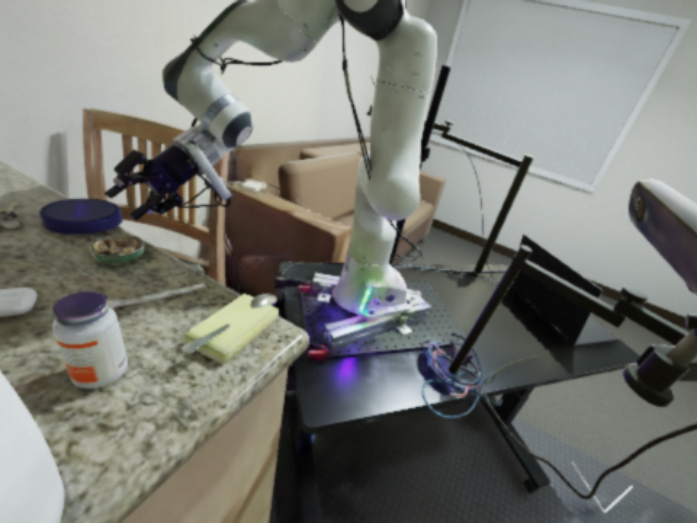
The white pill box seen at x=10, y=301 has a depth from the camera of 18 inches.
The pill bottle seen at x=102, y=353 has a depth from the camera of 15 inches.
The spot at x=93, y=146 has a depth from the camera of 46 inches.
The yellow sponge seen at x=254, y=320 has a depth from the camera of 20 inches.
The spot at x=83, y=228 has a depth from the camera of 26 inches.
The spot at x=398, y=368 has a depth from the camera of 31 inches.
A straight line from the keys seen at x=7, y=223 to the white pill box seen at x=10, y=301 would be 10 inches long.
